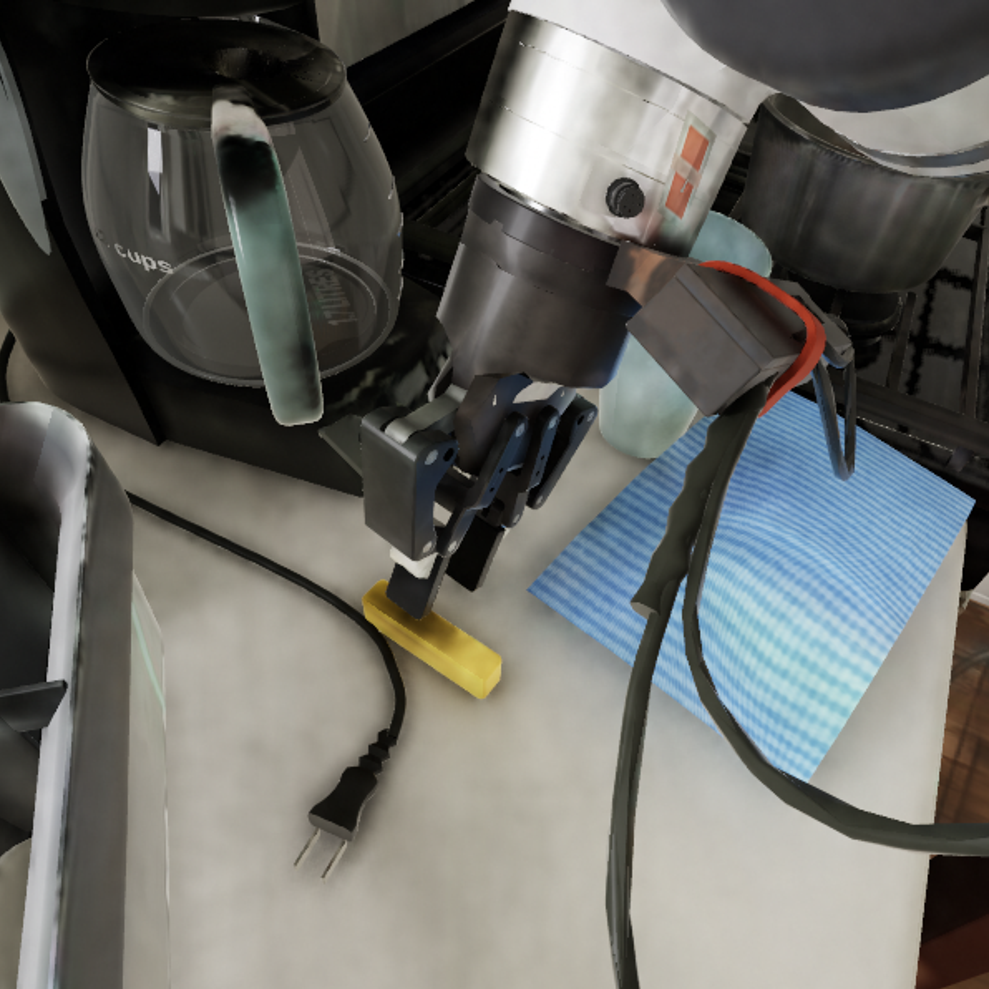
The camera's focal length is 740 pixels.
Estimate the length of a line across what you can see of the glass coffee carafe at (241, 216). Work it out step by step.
Physical span ~ 14.2 cm
Edge pixels: (107, 270), (386, 159)
Span in pixels = sqrt((386 - 107)**2 + (270 - 159)**2) = 300 px
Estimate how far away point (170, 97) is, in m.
0.313
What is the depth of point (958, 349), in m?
0.647
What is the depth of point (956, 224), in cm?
51.6
